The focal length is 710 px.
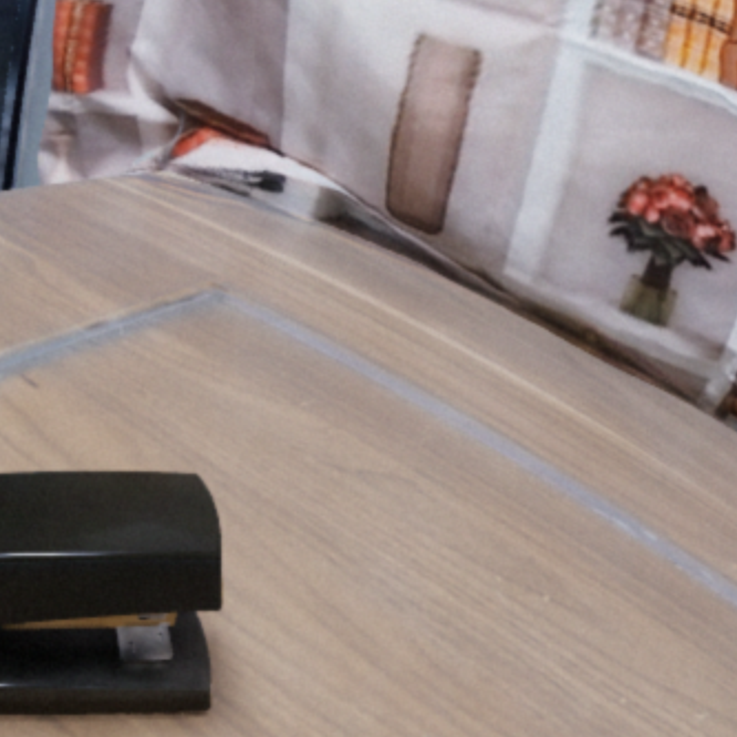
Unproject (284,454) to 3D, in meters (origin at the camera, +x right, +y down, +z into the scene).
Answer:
(-0.035, 0.036, 0.294)

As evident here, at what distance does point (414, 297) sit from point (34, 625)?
410 mm

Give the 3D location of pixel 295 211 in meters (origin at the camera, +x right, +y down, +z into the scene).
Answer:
(-0.061, -0.141, 0.625)

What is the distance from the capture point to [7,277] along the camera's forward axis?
35.4cm

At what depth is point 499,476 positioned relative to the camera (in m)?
0.34

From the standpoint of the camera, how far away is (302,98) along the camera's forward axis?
562mm

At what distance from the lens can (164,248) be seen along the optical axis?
17.98 inches

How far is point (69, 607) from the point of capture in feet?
0.45

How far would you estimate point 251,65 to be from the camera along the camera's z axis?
0.58 m

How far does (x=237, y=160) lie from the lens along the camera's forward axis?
0.62 meters

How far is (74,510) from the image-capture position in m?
0.14

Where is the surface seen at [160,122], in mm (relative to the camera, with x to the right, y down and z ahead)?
(-198, -254, 671)

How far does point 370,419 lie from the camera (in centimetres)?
34.5
